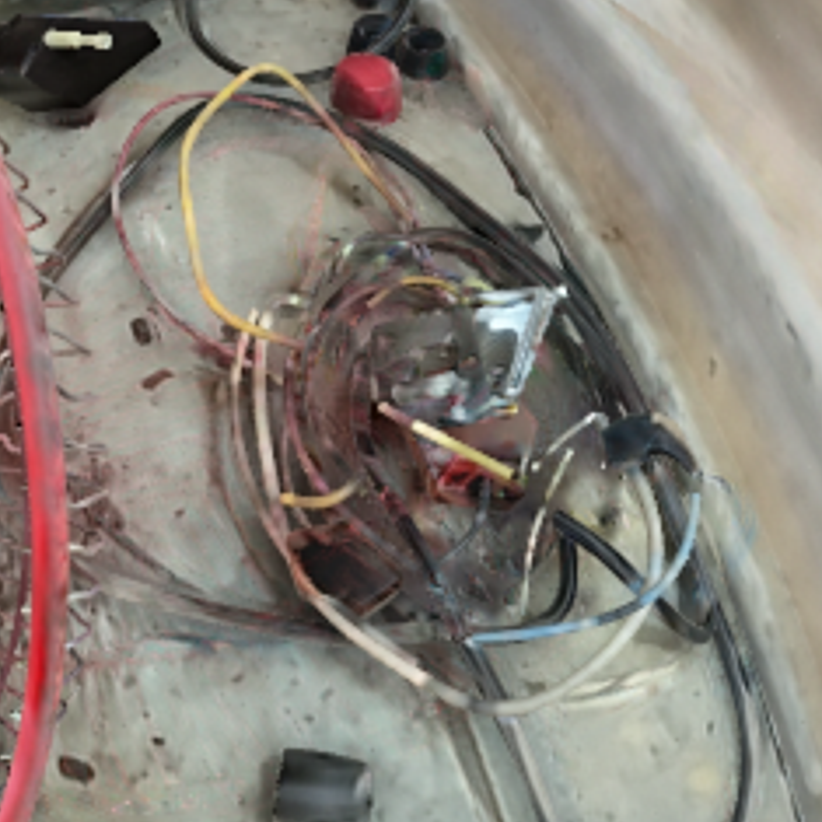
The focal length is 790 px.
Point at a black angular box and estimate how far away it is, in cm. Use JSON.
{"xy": [40, 75], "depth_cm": 25.5}
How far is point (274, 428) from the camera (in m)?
0.250
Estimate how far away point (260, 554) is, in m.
0.239
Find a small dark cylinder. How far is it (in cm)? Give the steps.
Location: (309, 788)
Edge pixels: (276, 792), (373, 792)
Size in the image = 373 − 276 = 97 px
Real size ≈ 2.6 cm
Distance from the camera = focal length × real size / size in the image = 790 × 2.6 / 97 = 21.2 cm
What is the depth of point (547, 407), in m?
0.253
